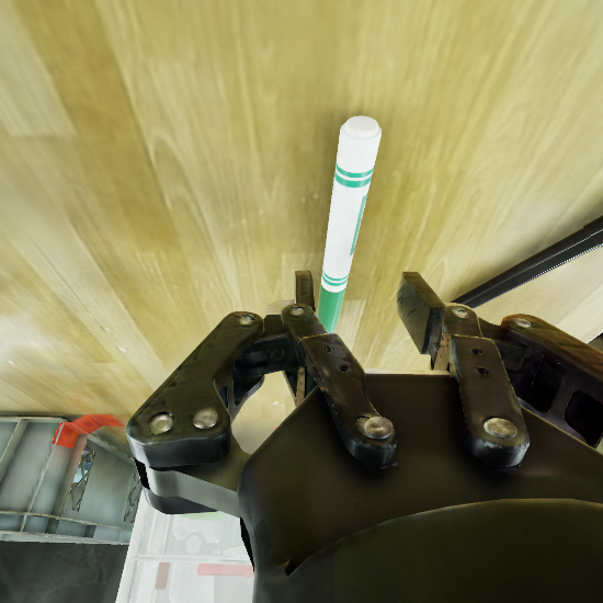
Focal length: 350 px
Compared with the jaws, the black marker seen at column 510, row 279 is off to the right.
Compared with the jaws, the surface at column 57, row 447 is off to the left.
Compared with the jaws, the surface at column 384, row 256 is off to the right.
For pointing at the surface at column 57, row 447, the required shift in the wrist image is down.
The axial distance from the jaws to the black marker seen at column 510, row 279 is 0.02 m.
Along the gripper's pointing direction, the surface at column 384, row 256 lies ahead of the fingertips by 0.03 m.
